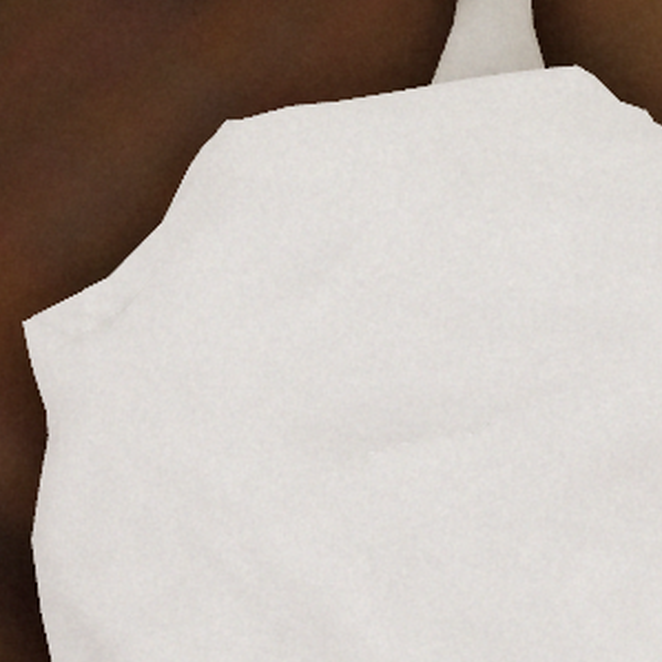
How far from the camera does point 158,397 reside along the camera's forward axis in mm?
73

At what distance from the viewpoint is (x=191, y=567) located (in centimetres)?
7.2

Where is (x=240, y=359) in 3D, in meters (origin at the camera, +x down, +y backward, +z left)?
(0.001, -0.071, 0.004)

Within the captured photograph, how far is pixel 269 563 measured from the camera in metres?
0.070

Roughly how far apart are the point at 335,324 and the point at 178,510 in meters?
0.011

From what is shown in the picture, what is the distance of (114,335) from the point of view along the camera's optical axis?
0.077 m

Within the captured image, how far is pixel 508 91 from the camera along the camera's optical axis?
79 millimetres

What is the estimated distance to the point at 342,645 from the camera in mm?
69

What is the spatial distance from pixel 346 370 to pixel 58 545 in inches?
0.63

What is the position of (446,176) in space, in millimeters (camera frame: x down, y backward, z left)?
(-7, -72, -5)

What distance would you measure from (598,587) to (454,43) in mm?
33

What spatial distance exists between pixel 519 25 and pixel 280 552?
3.4 cm

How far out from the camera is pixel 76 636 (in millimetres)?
77

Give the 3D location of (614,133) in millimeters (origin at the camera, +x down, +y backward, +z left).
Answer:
(-9, -75, -13)

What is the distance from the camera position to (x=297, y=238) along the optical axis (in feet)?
0.241

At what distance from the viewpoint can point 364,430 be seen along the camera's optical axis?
7.0 cm
